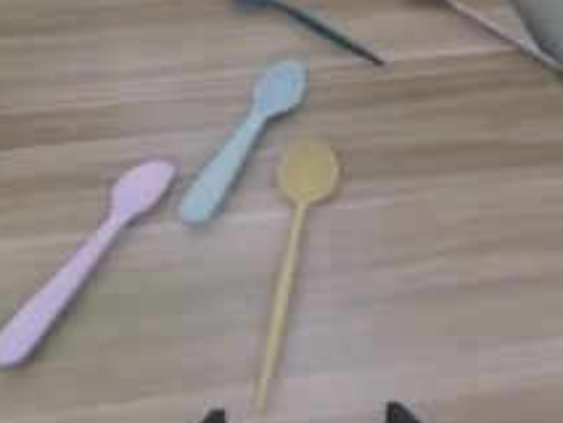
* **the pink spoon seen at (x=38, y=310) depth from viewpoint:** 23.5 cm
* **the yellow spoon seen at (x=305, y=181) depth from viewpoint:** 28.3 cm
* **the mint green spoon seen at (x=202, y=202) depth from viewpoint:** 27.0 cm
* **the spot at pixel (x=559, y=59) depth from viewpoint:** 33.8 cm
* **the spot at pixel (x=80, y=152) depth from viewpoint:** 31.5 cm
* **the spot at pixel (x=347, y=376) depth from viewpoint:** 21.0 cm
